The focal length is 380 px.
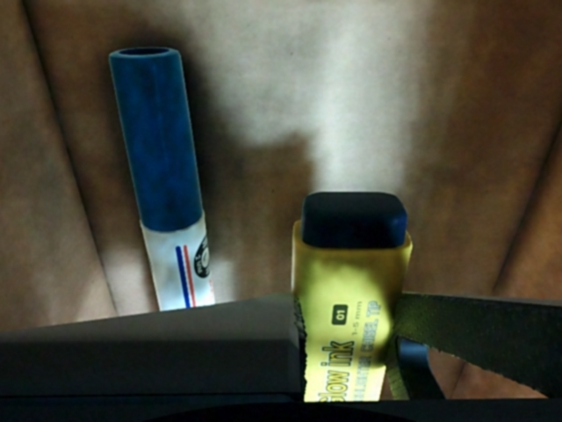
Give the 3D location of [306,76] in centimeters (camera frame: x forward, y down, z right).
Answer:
(8.9, -3.2, 0.6)

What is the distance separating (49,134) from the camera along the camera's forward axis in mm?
87

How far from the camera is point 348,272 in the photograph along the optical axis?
2.95 inches

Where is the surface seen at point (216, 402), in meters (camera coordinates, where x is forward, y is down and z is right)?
(0.016, 0.008, -0.003)

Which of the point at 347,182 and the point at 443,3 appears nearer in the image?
the point at 443,3

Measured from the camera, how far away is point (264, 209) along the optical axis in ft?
0.351

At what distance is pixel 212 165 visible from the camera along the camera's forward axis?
99 mm

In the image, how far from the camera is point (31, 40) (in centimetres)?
8.1

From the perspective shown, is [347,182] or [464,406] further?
[347,182]

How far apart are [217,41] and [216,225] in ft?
0.160

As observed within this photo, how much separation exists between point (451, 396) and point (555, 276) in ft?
0.269

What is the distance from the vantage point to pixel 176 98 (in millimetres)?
78

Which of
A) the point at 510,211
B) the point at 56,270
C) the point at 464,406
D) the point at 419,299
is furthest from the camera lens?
the point at 510,211

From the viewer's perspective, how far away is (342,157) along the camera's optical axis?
10.0 cm

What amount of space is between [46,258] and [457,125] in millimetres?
105

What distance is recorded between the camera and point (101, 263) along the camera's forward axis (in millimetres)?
113

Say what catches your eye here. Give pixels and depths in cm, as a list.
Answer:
- white marker [180,287]: 9.9 cm

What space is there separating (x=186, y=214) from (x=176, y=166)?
0.012m
